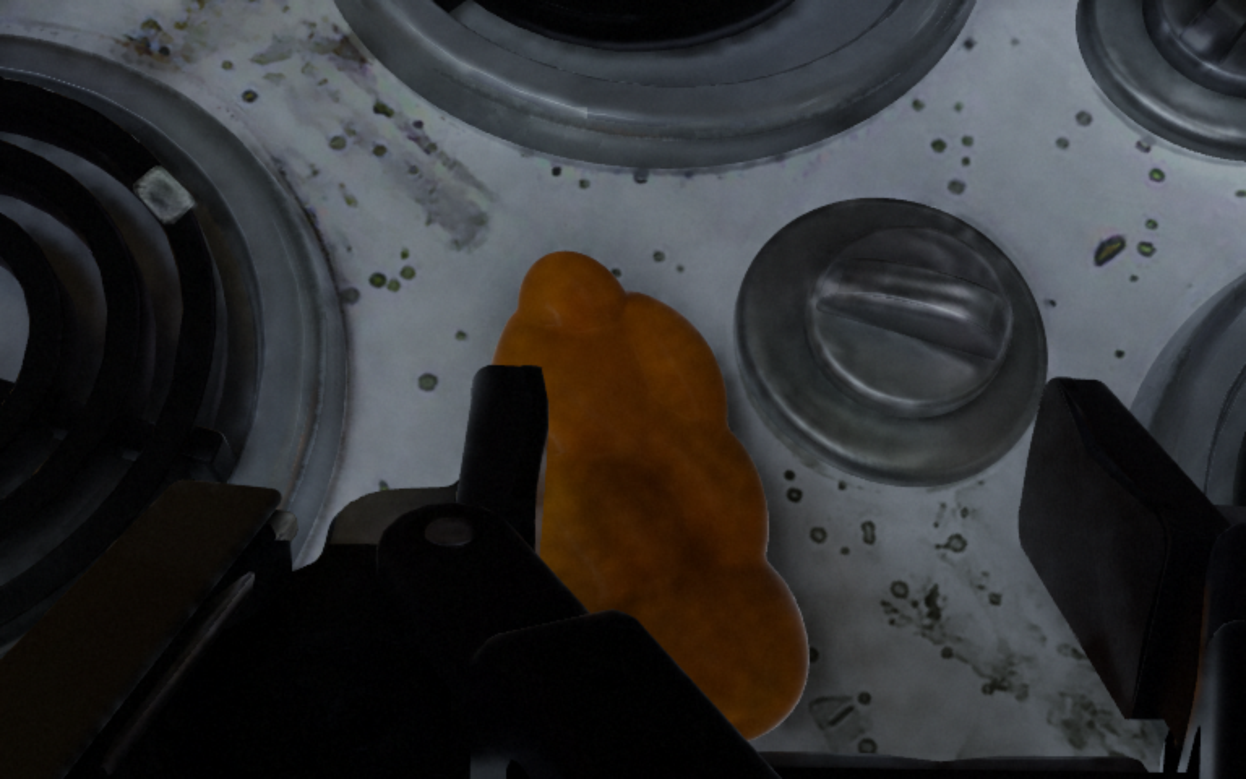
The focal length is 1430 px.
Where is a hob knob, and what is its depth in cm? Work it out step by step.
Position in the image: (945, 346)
Edge pixels: (816, 275), (999, 366)
Size in pixels = √((999 − 816)² + (366 − 275)²) = 204 px
True size ≈ 3.4 cm
Distance from the camera = focal length × true size ÷ size in pixels = 1430 × 3.4 ÷ 204 = 23.8 cm
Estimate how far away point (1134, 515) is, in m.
0.140
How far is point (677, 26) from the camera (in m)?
0.254
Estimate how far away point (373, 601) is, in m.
0.119
